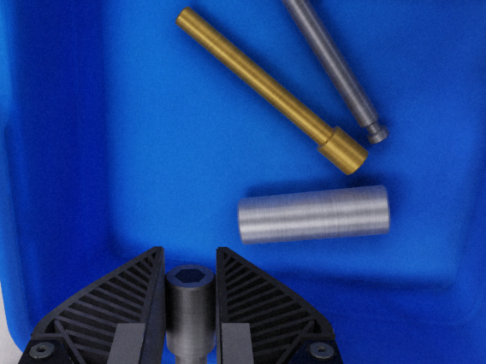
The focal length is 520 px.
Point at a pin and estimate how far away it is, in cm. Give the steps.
Position in the image: (222, 49)
Edge pixels: (179, 13), (361, 166)
Size in the image = √((361 − 179)² + (166 − 13)²) = 238 px
Actual size ≈ 11.0 cm
Distance = focal length × actual size ÷ size in the image = 520 × 11.0 ÷ 238 = 24.0 cm
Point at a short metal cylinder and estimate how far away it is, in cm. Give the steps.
Position in the image: (347, 210)
Edge pixels: (237, 223), (390, 208)
Size in the image = √((390 − 237)² + (223 − 208)²) = 154 px
Actual size ≈ 7.2 cm
Distance = focal length × actual size ÷ size in the image = 520 × 7.2 ÷ 154 = 24.3 cm
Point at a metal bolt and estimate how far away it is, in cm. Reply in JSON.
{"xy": [190, 293], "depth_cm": 14.4}
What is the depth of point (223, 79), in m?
0.254
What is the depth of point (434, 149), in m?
0.251
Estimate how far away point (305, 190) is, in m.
0.268
